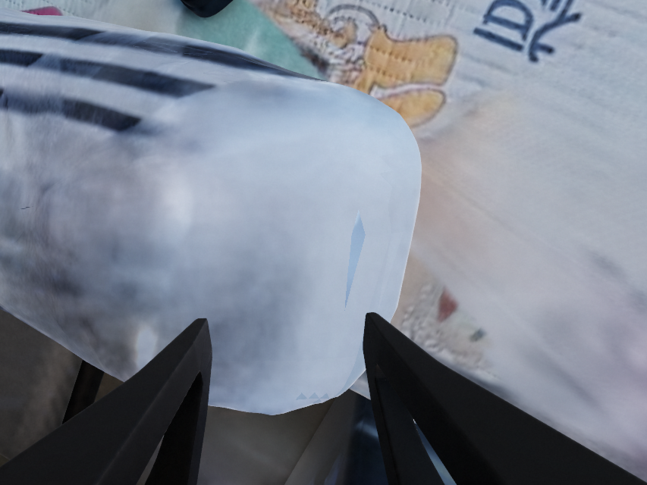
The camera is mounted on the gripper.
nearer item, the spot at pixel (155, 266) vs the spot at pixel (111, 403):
The spot at pixel (111, 403).
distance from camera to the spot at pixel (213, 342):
14.9 centimetres.
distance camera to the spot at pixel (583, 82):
24.4 centimetres.
